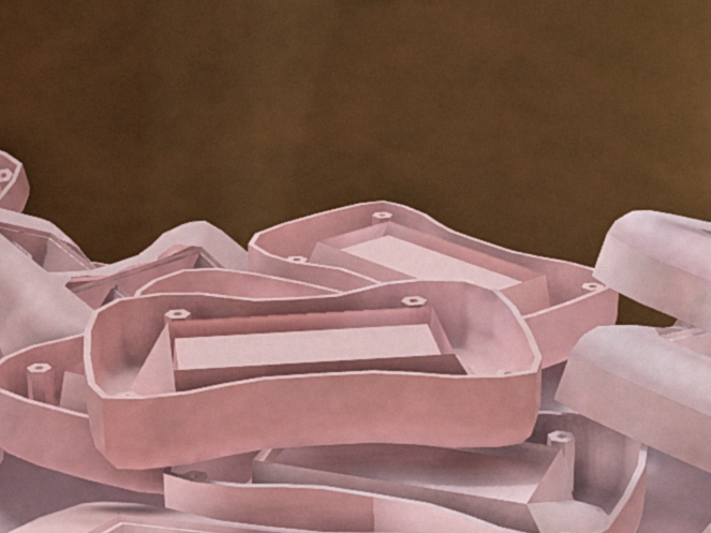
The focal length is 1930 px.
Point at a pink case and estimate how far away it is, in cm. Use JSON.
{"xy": [230, 354], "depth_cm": 37.0}
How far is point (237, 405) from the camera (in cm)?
35.1
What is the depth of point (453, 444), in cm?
35.7
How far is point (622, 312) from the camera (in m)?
0.483
